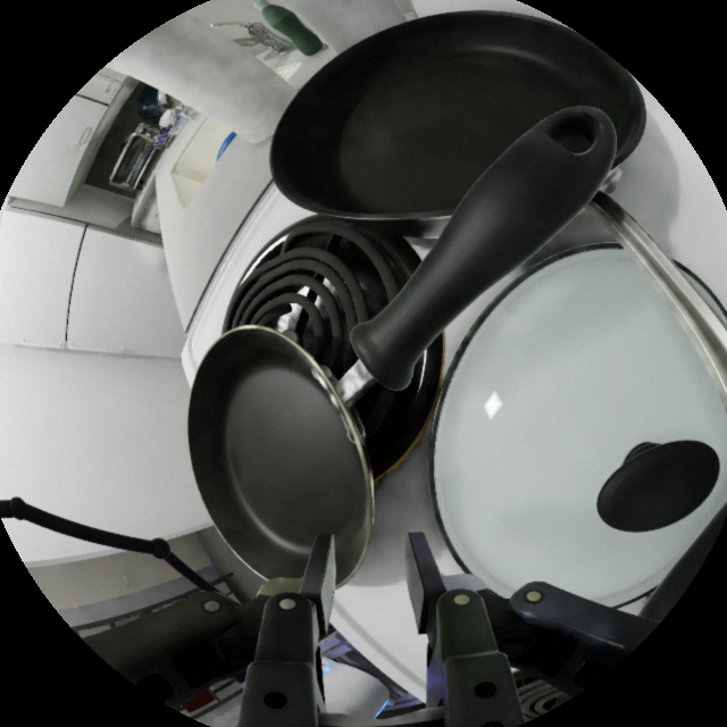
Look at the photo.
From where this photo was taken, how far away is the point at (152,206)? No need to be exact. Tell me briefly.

Approximately 96 cm.

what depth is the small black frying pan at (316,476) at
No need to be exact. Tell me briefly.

That's 18 cm.

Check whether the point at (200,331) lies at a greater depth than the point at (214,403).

yes

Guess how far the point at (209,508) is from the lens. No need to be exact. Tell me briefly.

Somewhere near 21 cm.

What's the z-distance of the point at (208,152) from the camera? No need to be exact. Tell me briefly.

Around 65 cm.

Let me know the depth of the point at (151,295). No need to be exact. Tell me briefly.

118 cm from the camera.

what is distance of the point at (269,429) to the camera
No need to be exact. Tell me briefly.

About 20 cm.

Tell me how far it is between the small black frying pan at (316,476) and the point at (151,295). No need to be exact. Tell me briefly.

approx 161 cm

